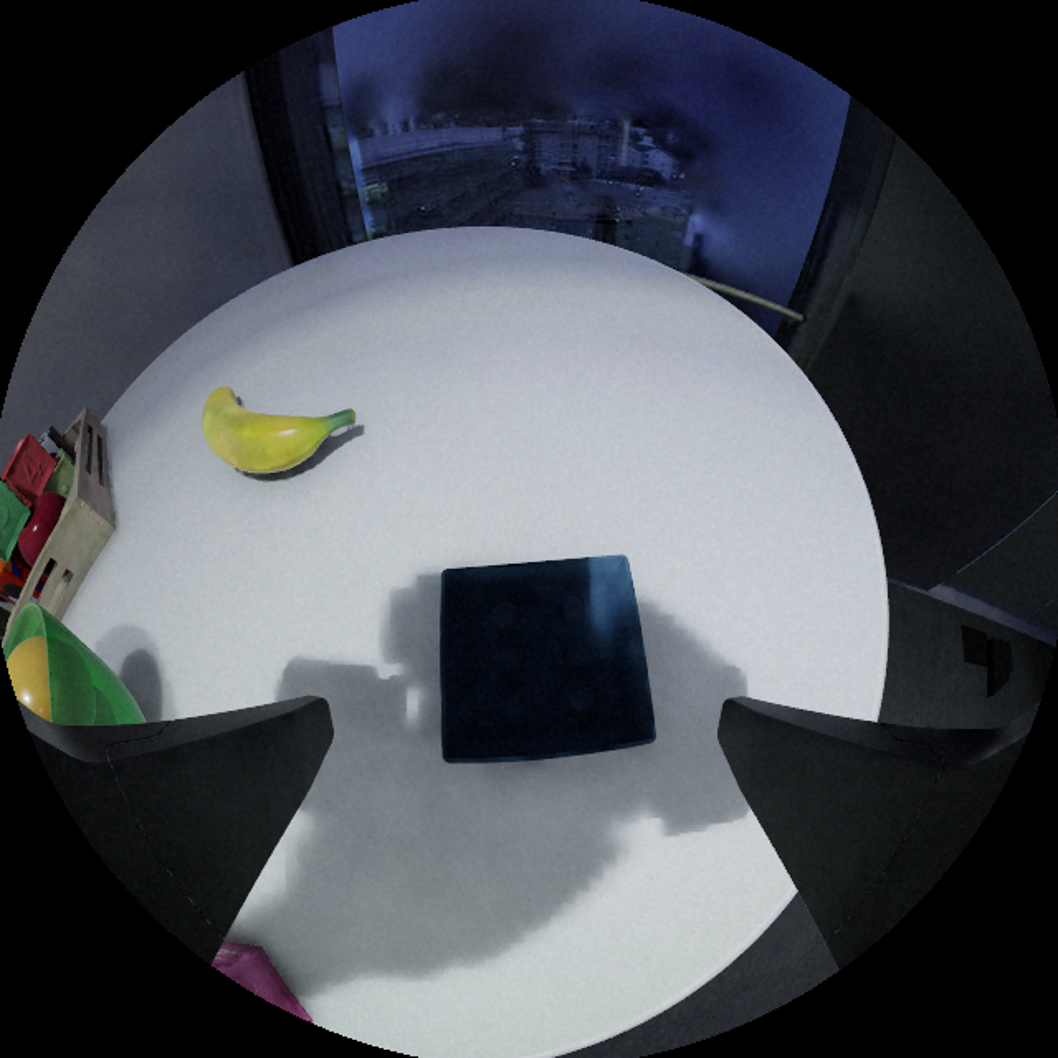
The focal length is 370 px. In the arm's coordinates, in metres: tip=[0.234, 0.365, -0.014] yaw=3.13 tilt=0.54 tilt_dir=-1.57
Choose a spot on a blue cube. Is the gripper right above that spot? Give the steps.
Blue cube: pixel (566, 686)
Going straight down, the gripper lands at: (526, 736)
Error right in the picture ~ 0.011 m
Error up in the picture ~ 0.013 m
Picture right, in the arm's axes = (cos(yaw), sin(yaw)) = (cos(3.13), sin(3.13)) = (-1.000, 0.012)
Picture up, in the arm's axes = (-sin(yaw), cos(yaw)) = (-0.012, -1.000)
Move = error right * picture right + error up * picture up = 0.011 * (-1.000, 0.012) + 0.013 * (-0.012, -1.000) = (-0.011, -0.013) m
Target = tip + move = (0.234, 0.365) + (-0.011, -0.013) = (0.223, 0.352) m
Length of the move = sqrt((-0.011)**2 + (-0.013)**2) = 0.017 m
Lined up (within 0.02 m)? 0.017 < 0.02, so yes
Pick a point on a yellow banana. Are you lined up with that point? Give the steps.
Yellow banana: pixel (250, 440)
Going straight down, the gripper lands at: (526, 736)
Error right in the picture ~ -0.158 m
Error up in the picture ~ 0.129 m
Picture right, in the arm's axes = (cos(yaw), sin(yaw)) = (cos(3.13), sin(3.13)) = (-1.000, 0.012)
Picture up, in the arm's axes = (-sin(yaw), cos(yaw)) = (-0.012, -1.000)
Move = error right * picture right + error up * picture up = -0.158 * (-1.000, 0.012) + 0.129 * (-0.012, -1.000) = (0.156, -0.131) m
Target = tip + move = (0.234, 0.365) + (0.156, -0.131) = (0.390, 0.234) m
Length of the move = sqrt(0.156**2 + (-0.131)**2) = 0.204 m
Lined up (within 0.02 m)? 0.204 >= 0.02, so no
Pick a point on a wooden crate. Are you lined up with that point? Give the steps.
Wooden crate: pixel (108, 529)
Going straight down, the gripper lands at: (526, 736)
Error right in the picture ~ -0.354 m
Error up in the picture ~ 0.085 m
Picture right, in the arm's axes = (cos(yaw), sin(yaw)) = (cos(3.13), sin(3.13)) = (-1.000, 0.012)
Picture up, in the arm's axes = (-sin(yaw), cos(yaw)) = (-0.012, -1.000)
Move = error right * picture right + error up * picture up = -0.354 * (-1.000, 0.012) + 0.085 * (-0.012, -1.000) = (0.353, -0.089) m
Target = tip + move = (0.234, 0.365) + (0.353, -0.089) = (0.587, 0.276) m
Length of the move = sqrt(0.353**2 + (-0.089)**2) = 0.364 m
Lined up (within 0.02 m)? 0.364 >= 0.02, so no
